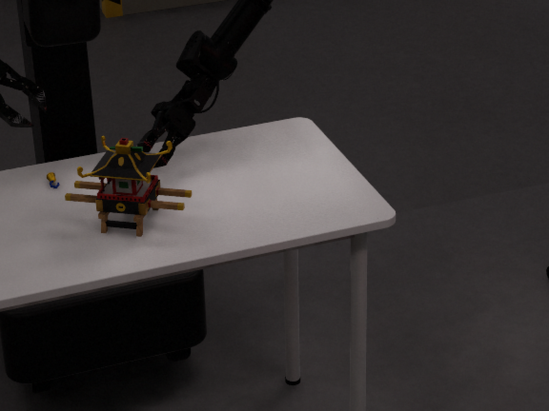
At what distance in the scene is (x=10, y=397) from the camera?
4119 millimetres

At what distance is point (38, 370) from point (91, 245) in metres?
0.825

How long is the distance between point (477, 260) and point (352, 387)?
1225mm

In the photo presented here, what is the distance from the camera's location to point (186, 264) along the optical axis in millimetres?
3211

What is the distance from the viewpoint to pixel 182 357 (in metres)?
4.161

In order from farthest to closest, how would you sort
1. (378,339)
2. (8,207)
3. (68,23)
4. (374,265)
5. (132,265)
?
(374,265), (378,339), (68,23), (8,207), (132,265)

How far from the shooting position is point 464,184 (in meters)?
5.165

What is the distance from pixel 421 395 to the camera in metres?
4.086

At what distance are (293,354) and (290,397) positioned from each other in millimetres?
121

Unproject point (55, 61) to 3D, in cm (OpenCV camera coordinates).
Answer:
(-58.6, -38.7, 392.2)

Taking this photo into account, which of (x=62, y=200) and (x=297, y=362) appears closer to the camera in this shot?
(x=62, y=200)

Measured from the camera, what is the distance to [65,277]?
3.165 meters

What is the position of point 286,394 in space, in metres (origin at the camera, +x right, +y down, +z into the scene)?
(0.033, 0.532, 4.104)

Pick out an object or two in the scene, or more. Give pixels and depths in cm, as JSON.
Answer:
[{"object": "trestle", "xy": [138, 223], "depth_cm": 330.4}, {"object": "roof", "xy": [140, 166], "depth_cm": 327.8}]

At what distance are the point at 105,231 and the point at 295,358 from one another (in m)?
0.965

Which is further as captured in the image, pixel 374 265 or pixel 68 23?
pixel 374 265

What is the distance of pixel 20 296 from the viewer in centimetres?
310.4

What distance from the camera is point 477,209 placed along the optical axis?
5.002 m
